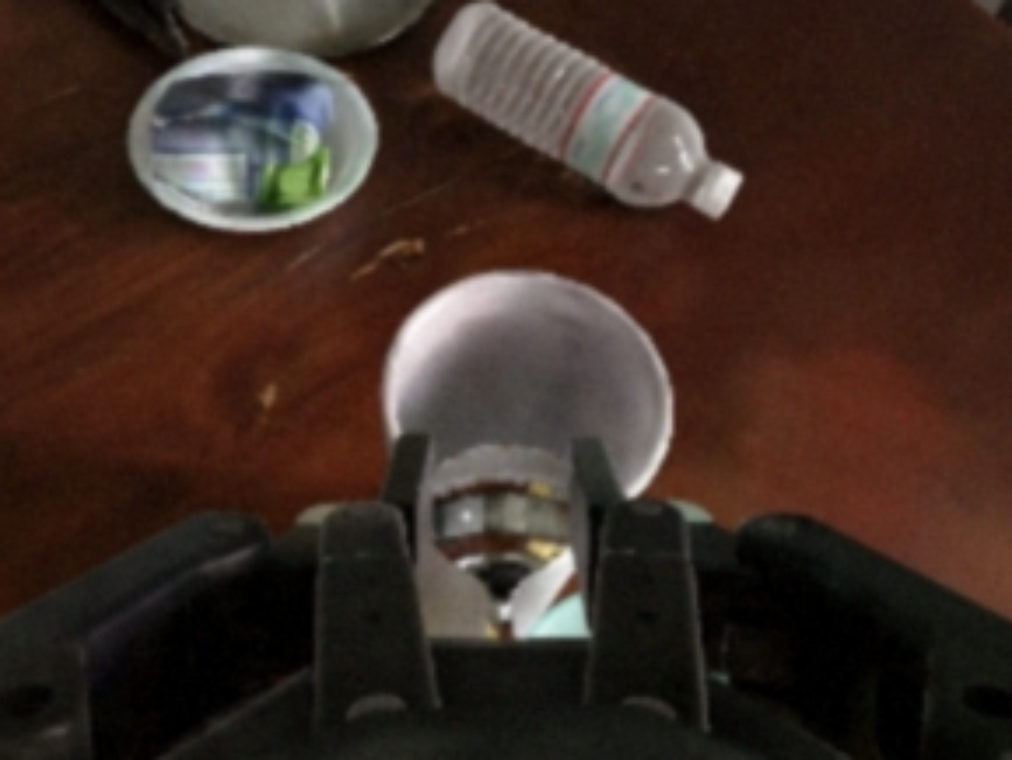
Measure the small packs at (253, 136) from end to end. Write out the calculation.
True span ≈ 8.8 cm
Edges: (150, 136), (322, 136)
Span in pixels = 322 − 150 = 172 px
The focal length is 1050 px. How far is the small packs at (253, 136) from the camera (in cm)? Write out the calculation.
Depth = focal length × true span / span in pixels = 1050 × 8.8 / 172 = 53.7 cm
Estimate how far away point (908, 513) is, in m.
0.544
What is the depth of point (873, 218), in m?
0.656
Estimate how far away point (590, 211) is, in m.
0.632
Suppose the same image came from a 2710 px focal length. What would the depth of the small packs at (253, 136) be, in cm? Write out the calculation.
Depth = focal length × true span / span in pixels = 2710 × 8.8 / 172 = 138.7 cm
